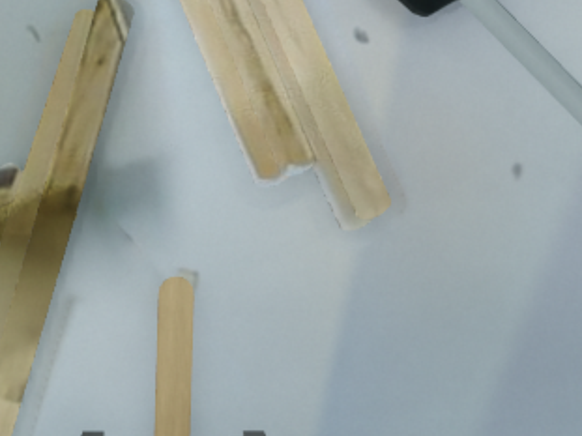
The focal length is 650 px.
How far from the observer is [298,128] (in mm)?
197

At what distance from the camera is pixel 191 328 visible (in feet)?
0.637

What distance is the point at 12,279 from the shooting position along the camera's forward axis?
183 mm

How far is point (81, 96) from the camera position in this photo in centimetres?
18.4

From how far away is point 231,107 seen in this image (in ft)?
0.641

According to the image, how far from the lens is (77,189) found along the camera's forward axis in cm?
18.5

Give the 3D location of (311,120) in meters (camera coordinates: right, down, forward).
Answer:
(0.005, -0.029, 0.200)

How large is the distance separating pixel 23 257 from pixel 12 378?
0.036 metres

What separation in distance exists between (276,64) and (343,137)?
30 mm

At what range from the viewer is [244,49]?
19.4 cm

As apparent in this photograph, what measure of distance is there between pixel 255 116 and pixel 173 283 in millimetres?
56

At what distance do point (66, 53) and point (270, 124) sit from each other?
6.4 centimetres

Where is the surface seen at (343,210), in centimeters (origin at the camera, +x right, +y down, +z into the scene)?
(1.5, -0.2, 20.1)

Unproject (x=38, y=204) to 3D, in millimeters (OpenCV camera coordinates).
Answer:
(-75, -4, 184)

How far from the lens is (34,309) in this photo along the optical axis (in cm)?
18.4

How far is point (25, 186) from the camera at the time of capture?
0.182 metres
